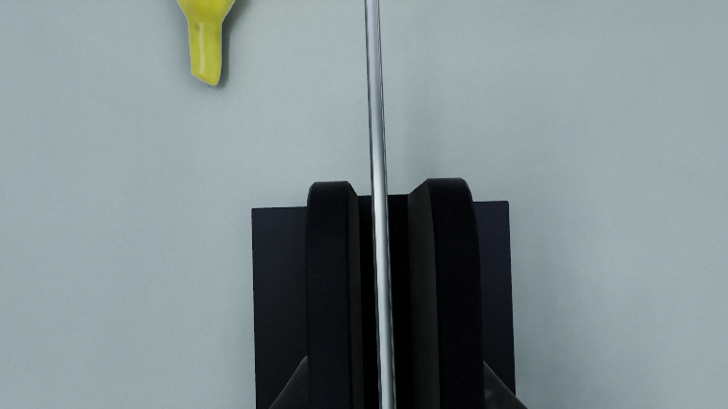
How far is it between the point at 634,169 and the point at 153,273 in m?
0.195

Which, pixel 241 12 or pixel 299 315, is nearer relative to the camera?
pixel 299 315

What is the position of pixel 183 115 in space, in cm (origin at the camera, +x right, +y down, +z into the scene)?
(-7.2, -3.6, 24.6)

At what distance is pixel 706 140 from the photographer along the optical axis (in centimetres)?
24.0

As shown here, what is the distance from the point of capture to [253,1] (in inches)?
9.69

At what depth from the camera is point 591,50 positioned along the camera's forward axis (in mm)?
242

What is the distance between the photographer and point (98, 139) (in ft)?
0.808

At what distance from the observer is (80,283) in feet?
0.804

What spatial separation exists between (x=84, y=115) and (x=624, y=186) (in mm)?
217

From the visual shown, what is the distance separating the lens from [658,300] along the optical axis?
239 mm

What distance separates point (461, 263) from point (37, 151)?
0.756ft

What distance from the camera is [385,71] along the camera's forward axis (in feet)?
0.800

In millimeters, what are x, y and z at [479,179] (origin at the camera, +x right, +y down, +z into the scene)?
(45, -10, 242)

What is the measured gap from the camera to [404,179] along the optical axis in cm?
24.3

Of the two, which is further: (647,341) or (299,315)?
(647,341)

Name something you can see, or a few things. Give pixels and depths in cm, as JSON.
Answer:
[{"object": "knife", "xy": [378, 121], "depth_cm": 6.6}, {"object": "yellow banana", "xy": [209, 66], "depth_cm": 23.2}]

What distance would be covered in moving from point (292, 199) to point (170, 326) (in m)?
0.070
